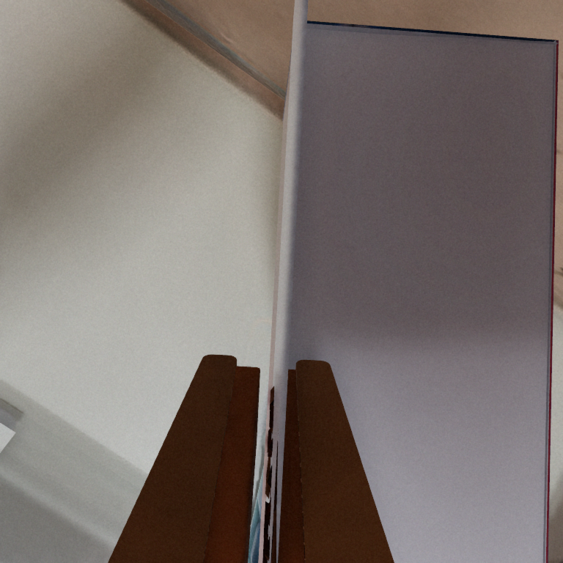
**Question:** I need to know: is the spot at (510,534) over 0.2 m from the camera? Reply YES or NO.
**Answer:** NO

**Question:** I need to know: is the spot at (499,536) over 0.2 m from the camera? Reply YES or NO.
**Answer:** NO

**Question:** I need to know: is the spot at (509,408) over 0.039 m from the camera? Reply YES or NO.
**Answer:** YES

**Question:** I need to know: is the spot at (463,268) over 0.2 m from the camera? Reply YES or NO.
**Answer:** NO

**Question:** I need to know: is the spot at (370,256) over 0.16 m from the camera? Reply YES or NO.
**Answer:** NO

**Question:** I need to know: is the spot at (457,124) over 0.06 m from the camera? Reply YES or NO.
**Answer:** YES

